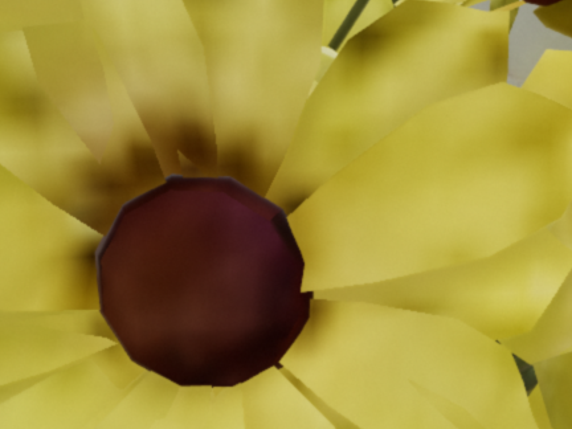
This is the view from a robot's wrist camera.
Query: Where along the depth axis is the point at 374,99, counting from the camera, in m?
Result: 0.035 meters
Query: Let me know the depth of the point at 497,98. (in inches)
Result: 1.2 inches
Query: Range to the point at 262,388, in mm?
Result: 35 millimeters
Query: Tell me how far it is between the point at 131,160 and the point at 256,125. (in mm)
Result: 6 millimeters
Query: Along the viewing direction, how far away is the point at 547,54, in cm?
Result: 3.3 centimeters
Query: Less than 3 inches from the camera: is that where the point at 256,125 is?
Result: yes
